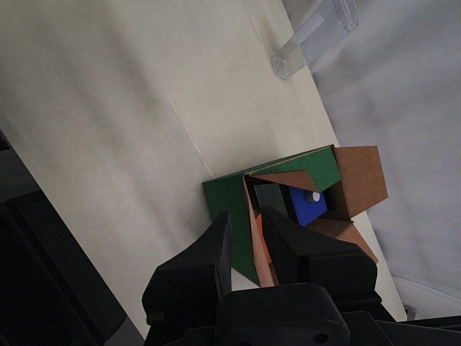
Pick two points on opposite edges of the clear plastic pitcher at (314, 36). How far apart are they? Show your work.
Physical size ≈ 7.7 cm
Edge pixels: (304, 22), (325, 51)
Size in the image = √((325 - 304)² + (51 - 22)²) = 36 px
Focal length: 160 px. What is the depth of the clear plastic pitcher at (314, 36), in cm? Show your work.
Depth = focal length × physical size / size in the image = 160 × 7.7 / 36 = 34.2 cm
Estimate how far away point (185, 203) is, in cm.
26.9
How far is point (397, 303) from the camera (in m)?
0.639
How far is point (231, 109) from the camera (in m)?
0.345
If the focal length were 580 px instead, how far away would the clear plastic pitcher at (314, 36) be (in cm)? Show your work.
Depth = focal length × physical size / size in the image = 580 × 7.7 / 36 = 124.1 cm
